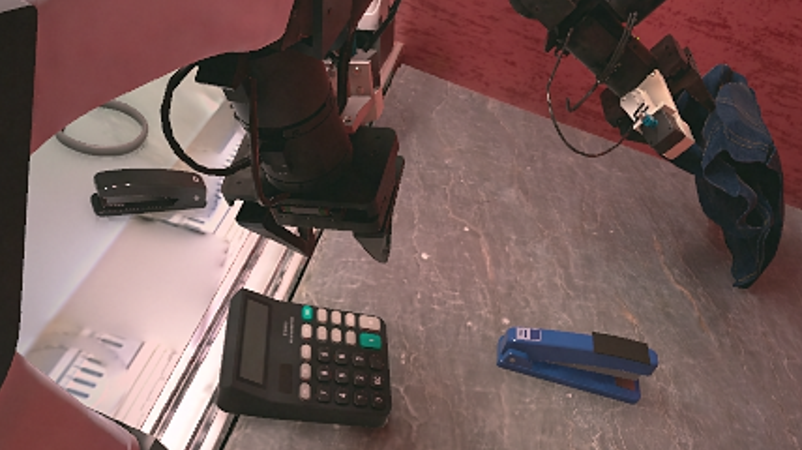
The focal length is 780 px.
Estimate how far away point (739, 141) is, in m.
0.842
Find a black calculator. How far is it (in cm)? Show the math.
Pixel: (353, 372)
Opposite edges: (223, 349), (389, 370)
Apparent size = sqrt((389 - 223)^2 + (370 - 349)^2) = 167 px
Actual size ≈ 14.4 cm
Depth = focal length * actual size / apparent size = 780 * 14.4 / 167 = 67.3 cm
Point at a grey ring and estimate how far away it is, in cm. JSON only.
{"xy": [105, 149], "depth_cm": 79.7}
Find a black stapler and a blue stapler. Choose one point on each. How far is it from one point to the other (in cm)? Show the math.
Black stapler: pixel (167, 184), depth ≈ 75.4 cm
Blue stapler: pixel (551, 357), depth ≈ 75.9 cm
Gap in the image plane ≈ 40.8 cm
Depth gap = 75.9 - 75.4 = 0.5 cm
Straight-line distance = sqrt(gap in the image plane^2 + depth gap^2) = sqrt(40.8^2 + 0.5^2) = 40.8 cm
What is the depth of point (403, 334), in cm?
75.7
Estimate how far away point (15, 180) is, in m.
0.183
